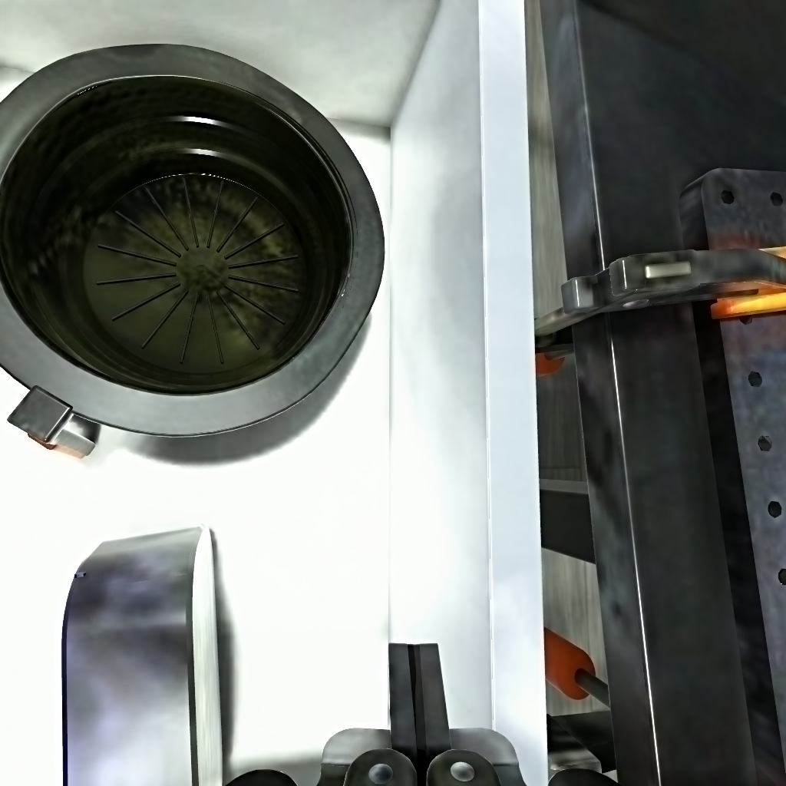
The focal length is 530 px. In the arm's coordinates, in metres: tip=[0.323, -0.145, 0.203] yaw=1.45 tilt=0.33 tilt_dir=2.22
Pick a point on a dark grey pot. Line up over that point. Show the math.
Dark grey pot: pixel (166, 180)
Spot straight below the gripper: (328, 556)
Error right in the picture ≈ -0.095 m
Error up in the picture ≈ 0.209 m
Picture right, in the arm's axes = (cos(yaw), sin(yaw)) = (cos(1.45), sin(1.45)) = (0.121, 0.993)
Picture up, in the arm's axes = (-sin(yaw), cos(yaw)) = (-0.993, 0.121)
Move = error right × picture right + error up × picture up = -0.095 × (0.121, 0.993) + 0.209 × (-0.993, 0.121) = (-0.219, -0.069) m
Target = tip + move = (0.323, -0.145) + (-0.219, -0.069) = (0.104, -0.214) m
Distance to move = √((-0.219)² + (-0.069)²) = 0.230 m
Lined up before moving (within 0.02 m)? 0.230 ≥ 0.02, so no
